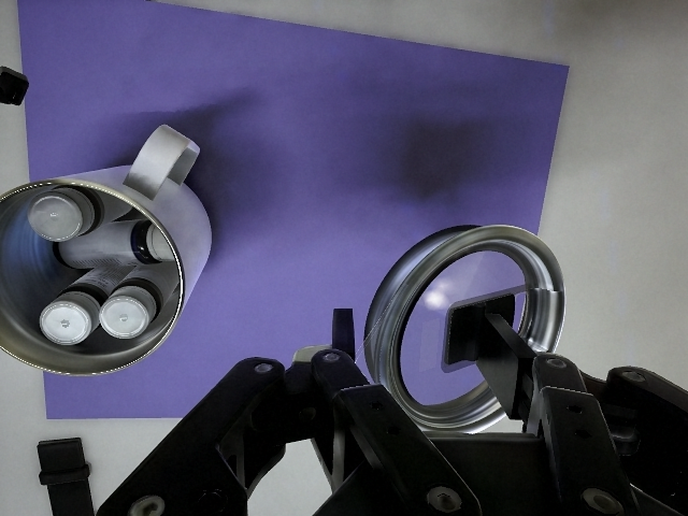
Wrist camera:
- depth of the spot at x=149, y=39: 0.247 metres
- greater camera distance (the spot at x=61, y=296, the spot at x=5, y=6): the spot at x=5, y=6
- camera depth of the spot at x=585, y=178: 0.318 metres
